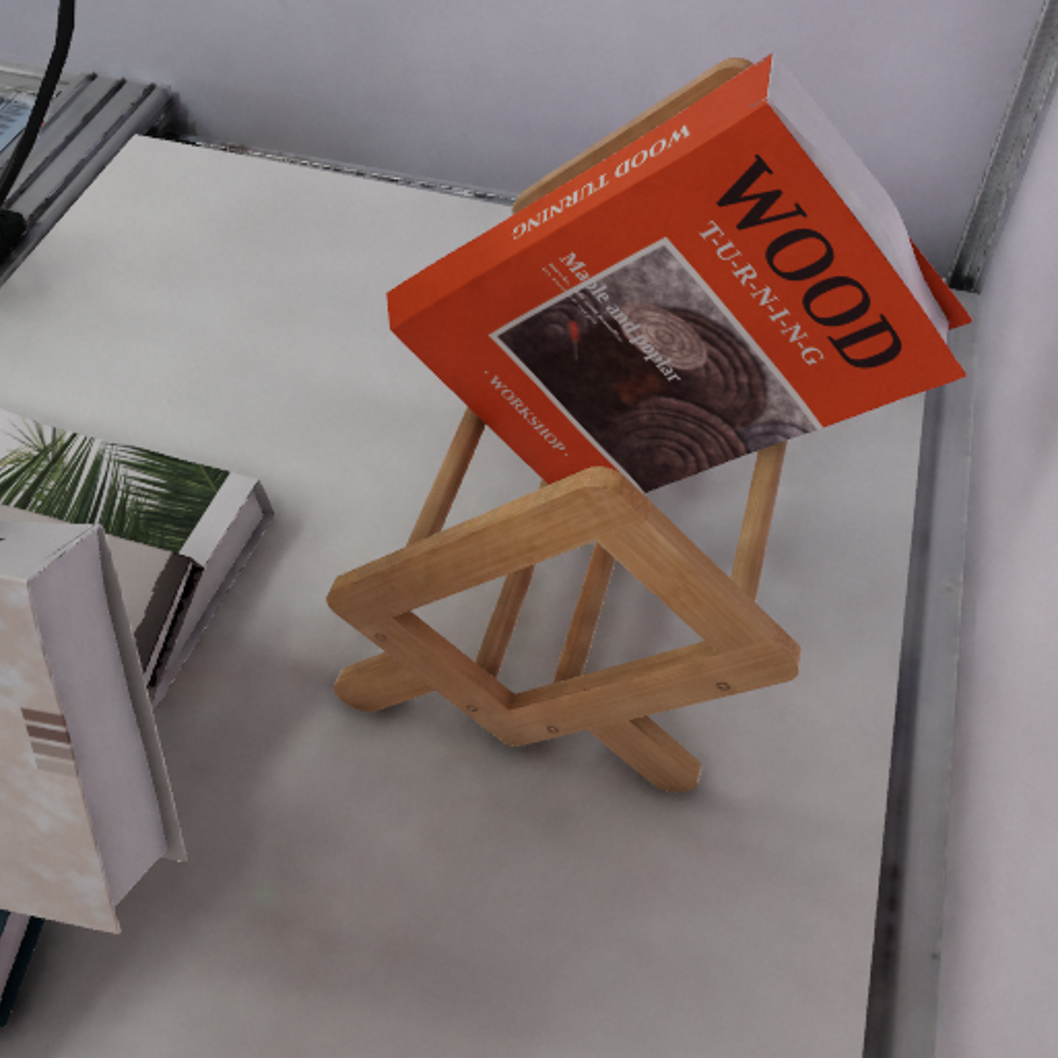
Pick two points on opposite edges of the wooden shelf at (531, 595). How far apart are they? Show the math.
Real span ≈ 21.8 cm
Edge pixels: (338, 575), (773, 620)
Apparent span = √((773 − 338)² + (620 − 575)²) = 437 px
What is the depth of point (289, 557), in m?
0.78
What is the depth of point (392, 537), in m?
0.79
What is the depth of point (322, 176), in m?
1.04
